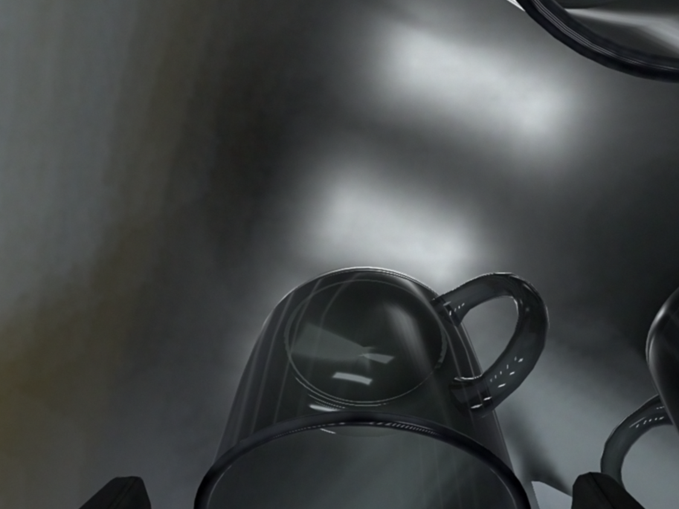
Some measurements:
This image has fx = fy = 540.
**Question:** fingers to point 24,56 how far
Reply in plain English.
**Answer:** Measured at the fingertips, my distance to point 24,56 is 10.1 cm.

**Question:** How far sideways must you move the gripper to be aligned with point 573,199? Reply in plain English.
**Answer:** The lateral move that lines the hand up with point 573,199 is 4.4 cm to the right.

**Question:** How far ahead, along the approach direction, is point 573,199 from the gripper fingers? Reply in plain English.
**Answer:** Counting only the direction the gripper points, point 573,199 is ahead of the jaw tips by 3.9 cm.

